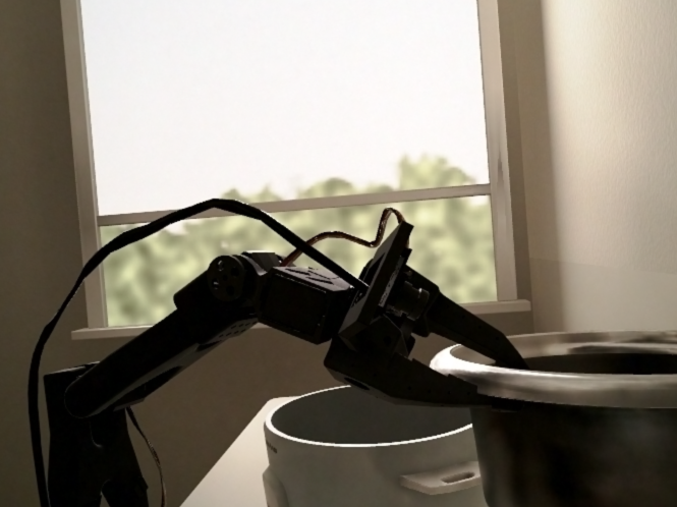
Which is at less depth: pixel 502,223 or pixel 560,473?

Pixel 560,473, it seems.

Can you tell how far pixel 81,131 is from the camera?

About 1.69m from the camera.

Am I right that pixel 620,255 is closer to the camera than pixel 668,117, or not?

no

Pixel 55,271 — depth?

Pixel 55,271 sits about 1.73m away.

